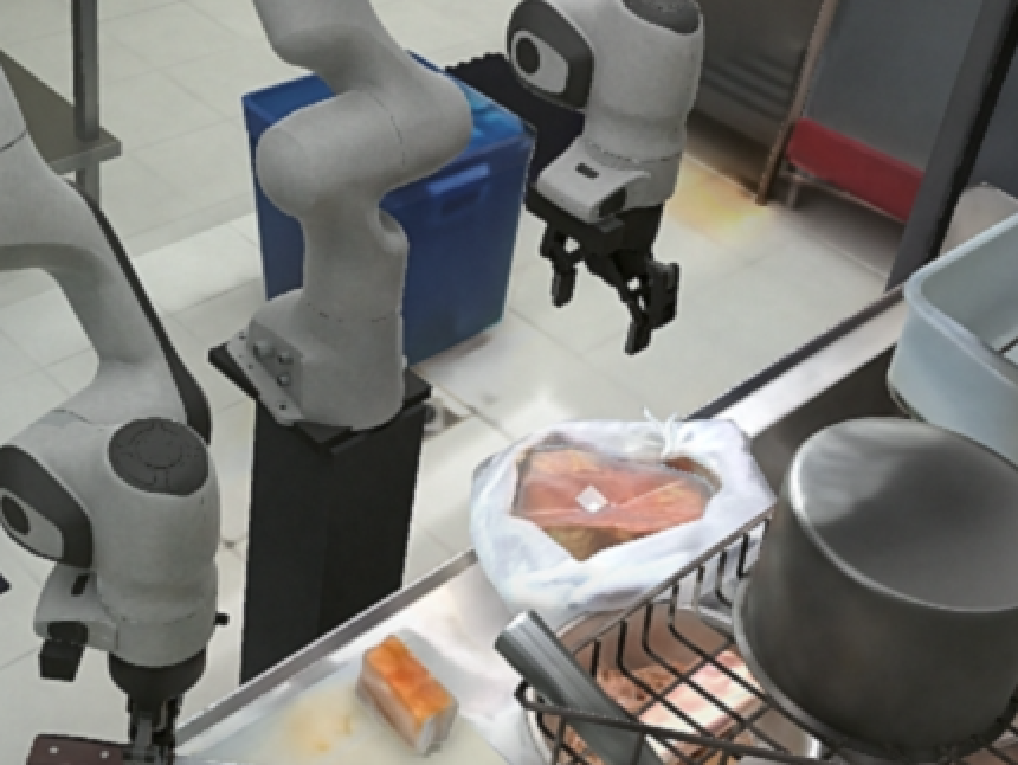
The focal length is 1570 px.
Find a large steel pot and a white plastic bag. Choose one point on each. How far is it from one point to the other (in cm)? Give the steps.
Large steel pot: at (858, 647), depth ≈ 93.6 cm
White plastic bag: at (739, 484), depth ≈ 157.3 cm
Difference in the image plane ≈ 2.9 cm
Depth difference = 157.3 - 93.6 = 63.7 cm
Straight-line distance = √(difference in the image plane² + depth difference²) = √(2.9² + 63.7²) = 63.8 cm
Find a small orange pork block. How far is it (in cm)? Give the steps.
Pixel: (427, 711)
Edges: (362, 656), (444, 738)
Size in pixels = √((444 - 362)² + (738 - 656)²) = 116 px
True size ≈ 10.4 cm
Distance from the camera = focal length · true size / size in pixels = 1570 · 10.4 / 116 = 140.8 cm
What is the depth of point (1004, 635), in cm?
92.0
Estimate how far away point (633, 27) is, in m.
1.261
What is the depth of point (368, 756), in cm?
138.5
